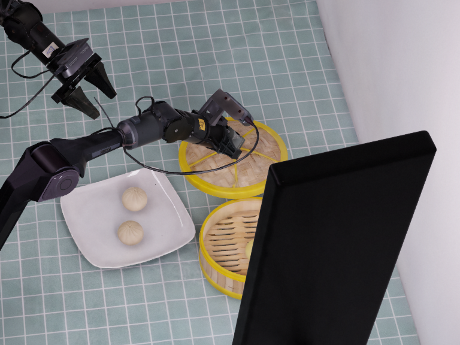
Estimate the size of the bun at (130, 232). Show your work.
Real span: about 5.2 cm
Edges: (117, 232), (143, 232)
Apparent span = 143 - 117 = 26 px
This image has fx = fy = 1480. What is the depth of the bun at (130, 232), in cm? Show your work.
Distance from the camera = focal length * real span / apparent span = 1480 * 5.2 / 26 = 296.0 cm
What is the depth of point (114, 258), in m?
2.922
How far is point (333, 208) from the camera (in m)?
1.631
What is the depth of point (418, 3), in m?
2.578
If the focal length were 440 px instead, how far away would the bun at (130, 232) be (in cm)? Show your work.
Distance from the camera = focal length * real span / apparent span = 440 * 5.2 / 26 = 88.0 cm
